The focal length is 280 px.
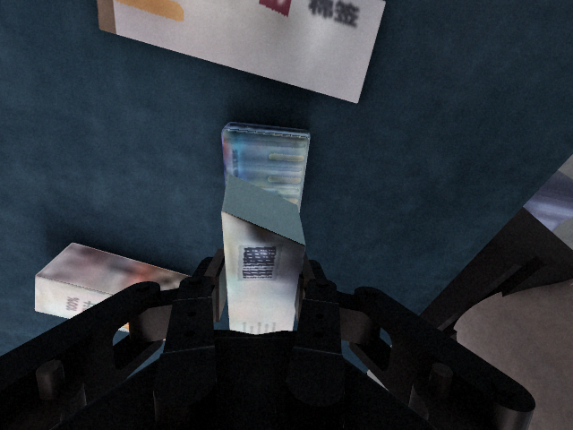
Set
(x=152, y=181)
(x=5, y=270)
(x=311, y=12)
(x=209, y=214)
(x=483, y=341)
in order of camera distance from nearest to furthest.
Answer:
(x=311, y=12)
(x=152, y=181)
(x=209, y=214)
(x=5, y=270)
(x=483, y=341)

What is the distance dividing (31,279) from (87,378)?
272 millimetres

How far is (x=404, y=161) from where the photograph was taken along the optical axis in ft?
0.659

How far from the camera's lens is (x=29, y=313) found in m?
0.306

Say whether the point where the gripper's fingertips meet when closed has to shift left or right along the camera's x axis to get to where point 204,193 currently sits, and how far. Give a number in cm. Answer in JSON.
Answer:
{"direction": "left", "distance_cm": 4.9}

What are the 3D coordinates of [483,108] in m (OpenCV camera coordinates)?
(0.124, -0.067, 0.179)

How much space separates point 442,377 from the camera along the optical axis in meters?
0.072

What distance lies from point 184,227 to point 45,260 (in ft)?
0.465

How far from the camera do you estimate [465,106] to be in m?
0.178

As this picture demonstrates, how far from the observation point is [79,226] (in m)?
0.231

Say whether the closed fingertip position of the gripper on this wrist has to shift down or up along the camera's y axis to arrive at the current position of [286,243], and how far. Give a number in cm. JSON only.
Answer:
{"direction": "up", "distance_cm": 1.9}

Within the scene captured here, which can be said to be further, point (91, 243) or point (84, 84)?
point (91, 243)

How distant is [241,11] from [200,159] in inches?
3.63

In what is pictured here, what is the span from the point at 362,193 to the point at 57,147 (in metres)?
0.217

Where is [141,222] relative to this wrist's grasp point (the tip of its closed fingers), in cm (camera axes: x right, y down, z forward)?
(-10.6, -2.4, 7.7)

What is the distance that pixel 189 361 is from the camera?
61 millimetres

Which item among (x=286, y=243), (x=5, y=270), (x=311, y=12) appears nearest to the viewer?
(x=286, y=243)

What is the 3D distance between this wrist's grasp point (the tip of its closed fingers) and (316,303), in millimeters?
66

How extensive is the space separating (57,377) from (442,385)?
0.313 feet

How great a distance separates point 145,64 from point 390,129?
15.4 centimetres

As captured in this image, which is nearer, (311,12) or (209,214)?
(311,12)

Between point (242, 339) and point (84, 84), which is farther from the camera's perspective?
point (84, 84)

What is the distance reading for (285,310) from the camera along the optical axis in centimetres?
14.5

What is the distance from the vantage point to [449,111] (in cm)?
18.0

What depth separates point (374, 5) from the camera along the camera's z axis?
5.44 inches

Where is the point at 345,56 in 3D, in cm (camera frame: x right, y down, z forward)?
(3.2, -8.5, 15.1)

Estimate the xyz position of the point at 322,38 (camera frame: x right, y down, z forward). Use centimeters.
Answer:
(1.9, -9.2, 14.6)
